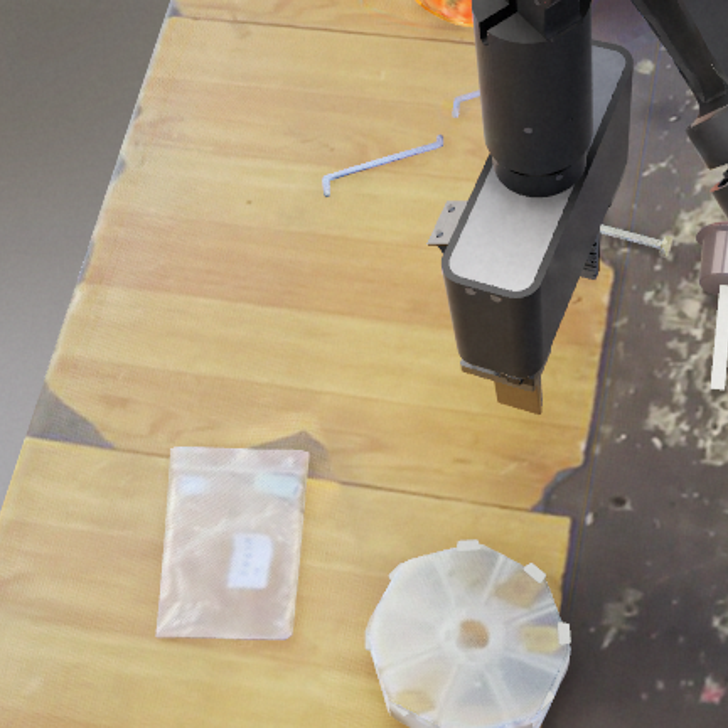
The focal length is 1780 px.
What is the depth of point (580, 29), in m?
0.709
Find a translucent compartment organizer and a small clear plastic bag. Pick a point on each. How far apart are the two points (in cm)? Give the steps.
Translucent compartment organizer: at (477, 605), depth ~ 88.2 cm
Small clear plastic bag: at (251, 528), depth ~ 94.0 cm
Gap across the image ~ 11.9 cm
Depth gap = 94.0 - 88.2 = 5.8 cm
Straight-line distance = sqrt(gap across the image**2 + depth gap**2) = sqrt(11.9**2 + 5.8**2) = 13.2 cm
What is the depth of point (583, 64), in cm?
72.9
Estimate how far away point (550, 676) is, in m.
0.860
